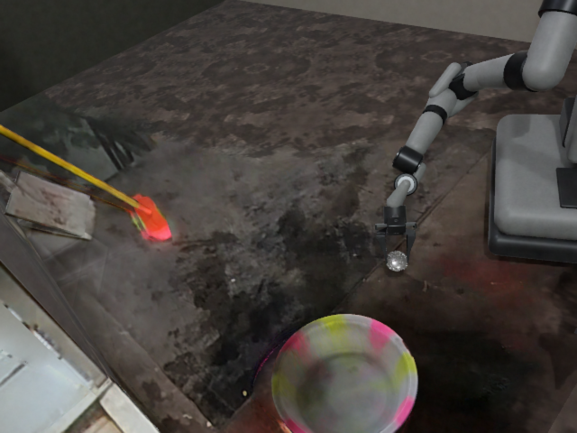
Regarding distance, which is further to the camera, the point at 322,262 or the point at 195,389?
the point at 322,262

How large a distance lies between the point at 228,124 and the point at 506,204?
1318 mm

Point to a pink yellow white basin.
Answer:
(323, 390)

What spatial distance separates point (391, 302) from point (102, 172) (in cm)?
140.6

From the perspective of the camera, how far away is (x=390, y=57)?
226.7 centimetres

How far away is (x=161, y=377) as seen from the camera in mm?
1193

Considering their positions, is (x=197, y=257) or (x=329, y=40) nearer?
(x=197, y=257)

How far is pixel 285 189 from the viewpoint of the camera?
5.459 ft

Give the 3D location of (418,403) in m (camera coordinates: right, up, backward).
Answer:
(0.290, -0.417, -1.017)

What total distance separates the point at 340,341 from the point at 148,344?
546 mm

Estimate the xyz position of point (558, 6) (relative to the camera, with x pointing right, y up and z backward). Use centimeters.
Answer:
(54.6, 42.4, -92.4)

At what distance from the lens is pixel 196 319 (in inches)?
51.57

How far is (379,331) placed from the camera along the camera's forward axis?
1064 millimetres

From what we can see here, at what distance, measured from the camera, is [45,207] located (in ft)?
5.42

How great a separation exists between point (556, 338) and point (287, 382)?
63.6cm

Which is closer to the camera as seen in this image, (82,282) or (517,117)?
(517,117)

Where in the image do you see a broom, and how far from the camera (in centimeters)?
(145,209), 160.6 centimeters

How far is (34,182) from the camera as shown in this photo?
1698 millimetres

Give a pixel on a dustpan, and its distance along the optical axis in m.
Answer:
(34, 198), 1.642 m

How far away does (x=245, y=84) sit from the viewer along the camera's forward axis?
7.755 ft
